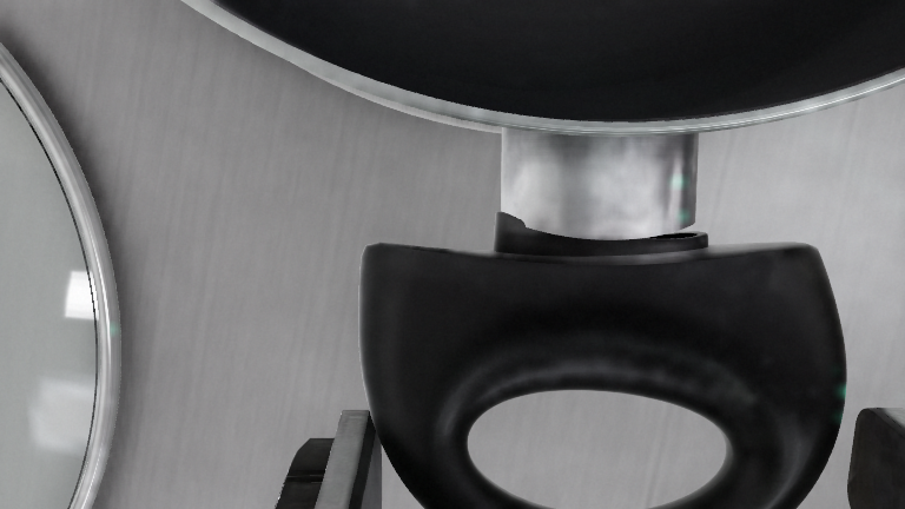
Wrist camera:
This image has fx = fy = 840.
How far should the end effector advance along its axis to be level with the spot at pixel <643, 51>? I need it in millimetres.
78 mm
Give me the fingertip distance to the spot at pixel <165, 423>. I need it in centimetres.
14 cm
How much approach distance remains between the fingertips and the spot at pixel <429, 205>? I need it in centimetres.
8 cm
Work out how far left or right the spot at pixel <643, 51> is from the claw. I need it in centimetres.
2 cm right
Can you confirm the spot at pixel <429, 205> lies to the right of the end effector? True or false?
false
